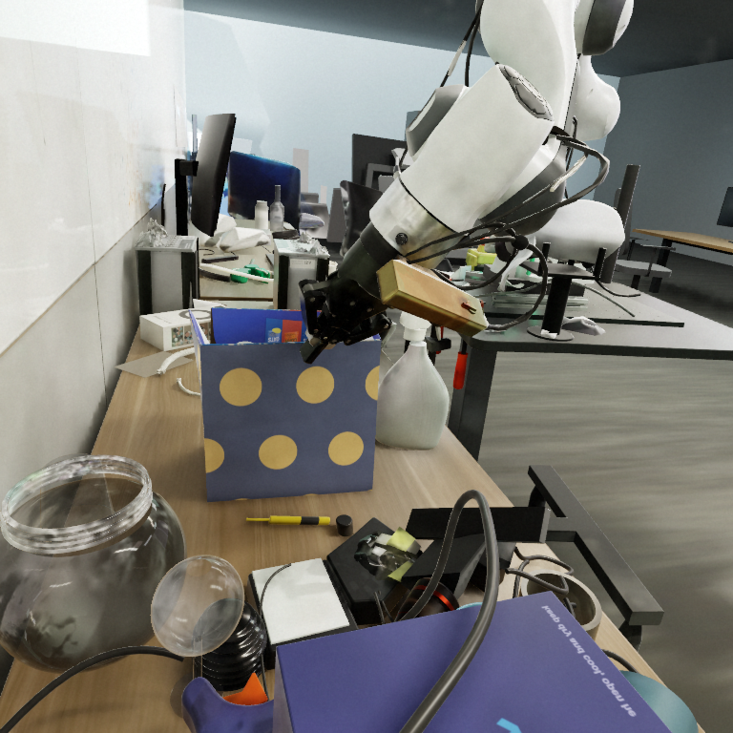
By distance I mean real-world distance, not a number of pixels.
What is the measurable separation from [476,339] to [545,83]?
407 millimetres

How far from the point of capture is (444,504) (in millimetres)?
802

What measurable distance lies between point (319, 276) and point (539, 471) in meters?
0.91

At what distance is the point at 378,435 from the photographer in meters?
0.95

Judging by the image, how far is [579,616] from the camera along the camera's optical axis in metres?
0.60

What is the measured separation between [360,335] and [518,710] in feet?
1.47

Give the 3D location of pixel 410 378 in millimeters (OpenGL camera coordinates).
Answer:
(73, -20, -897)

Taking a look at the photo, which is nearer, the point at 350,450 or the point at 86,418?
the point at 350,450

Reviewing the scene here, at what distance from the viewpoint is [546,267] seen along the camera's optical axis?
58.5 centimetres

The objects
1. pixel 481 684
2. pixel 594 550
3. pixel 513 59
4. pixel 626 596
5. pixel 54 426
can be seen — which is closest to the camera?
pixel 481 684

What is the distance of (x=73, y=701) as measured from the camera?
47.6cm

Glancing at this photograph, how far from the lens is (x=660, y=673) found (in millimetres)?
1283

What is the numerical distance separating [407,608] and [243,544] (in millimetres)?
252

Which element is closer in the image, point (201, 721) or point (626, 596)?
point (201, 721)

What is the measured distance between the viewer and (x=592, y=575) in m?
1.58

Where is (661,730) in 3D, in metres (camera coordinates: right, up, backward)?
(0.121, -0.149, -0.224)

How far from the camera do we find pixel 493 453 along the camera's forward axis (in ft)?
7.23

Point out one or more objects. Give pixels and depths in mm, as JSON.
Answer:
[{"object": "round clear glass", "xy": [183, 617], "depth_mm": 421}, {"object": "grey box", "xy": [162, 256], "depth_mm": 1382}, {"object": "flat rectangular sheet", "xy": [149, 362], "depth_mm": 1205}, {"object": "blue polka-dot box", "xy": [295, 427], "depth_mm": 750}, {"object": "spray bottle", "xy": [418, 415], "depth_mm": 914}]
